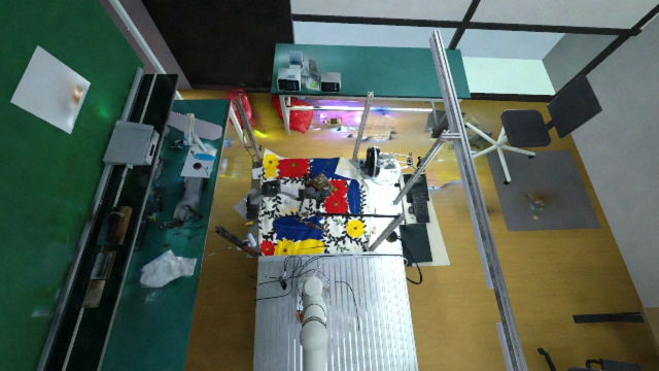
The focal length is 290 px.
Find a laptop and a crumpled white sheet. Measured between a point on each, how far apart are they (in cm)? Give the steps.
Laptop: at (419, 236), depth ≈ 223.8 cm
Crumpled white sheet: at (174, 265), depth ≈ 211.5 cm
Gap in the image plane ≈ 180.8 cm
Depth gap = 223.8 − 211.5 = 12.3 cm
Total distance = √(gap in the image plane² + depth gap²) = √(180.8² + 12.3²) = 181.2 cm
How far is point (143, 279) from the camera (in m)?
2.08
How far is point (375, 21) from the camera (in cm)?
273.7
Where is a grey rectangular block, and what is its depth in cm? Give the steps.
Pixel: (137, 141)
Edge pixels: (110, 139), (147, 150)
Apparent span = √((147 − 110)² + (150 − 139)²) = 39 px
Actual span ≈ 25.8 cm
Distance from the camera = focal length × actual span ÷ apparent span = 290 × 25.8 ÷ 39 = 191.8 cm
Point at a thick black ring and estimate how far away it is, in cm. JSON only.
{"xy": [374, 157], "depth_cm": 221.5}
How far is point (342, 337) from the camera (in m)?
1.91
